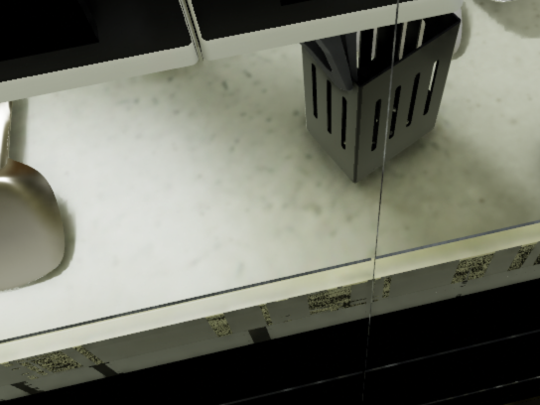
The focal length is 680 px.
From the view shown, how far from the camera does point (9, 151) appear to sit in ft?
1.861

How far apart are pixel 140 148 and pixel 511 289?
0.319 meters

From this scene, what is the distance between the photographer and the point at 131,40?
0.218 m

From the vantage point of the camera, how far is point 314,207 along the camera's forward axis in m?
0.516

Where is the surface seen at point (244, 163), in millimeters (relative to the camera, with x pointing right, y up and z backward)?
(-19, 31, -540)

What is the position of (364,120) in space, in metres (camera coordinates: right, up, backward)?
(0.061, 0.052, -0.434)

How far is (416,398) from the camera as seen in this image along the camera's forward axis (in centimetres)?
91.4

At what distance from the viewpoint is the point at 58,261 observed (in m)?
0.512

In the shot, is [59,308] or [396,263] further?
[59,308]

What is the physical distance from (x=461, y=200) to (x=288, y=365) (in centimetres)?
22.2

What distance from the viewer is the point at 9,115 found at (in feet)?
1.847

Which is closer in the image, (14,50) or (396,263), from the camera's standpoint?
(14,50)

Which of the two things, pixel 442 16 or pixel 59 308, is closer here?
pixel 442 16

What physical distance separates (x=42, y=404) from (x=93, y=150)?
0.207 meters

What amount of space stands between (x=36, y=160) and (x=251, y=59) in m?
0.192

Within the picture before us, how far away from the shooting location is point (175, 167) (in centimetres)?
54.5

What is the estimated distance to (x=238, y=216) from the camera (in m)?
0.519

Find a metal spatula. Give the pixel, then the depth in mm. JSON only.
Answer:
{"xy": [12, 222], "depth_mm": 513}
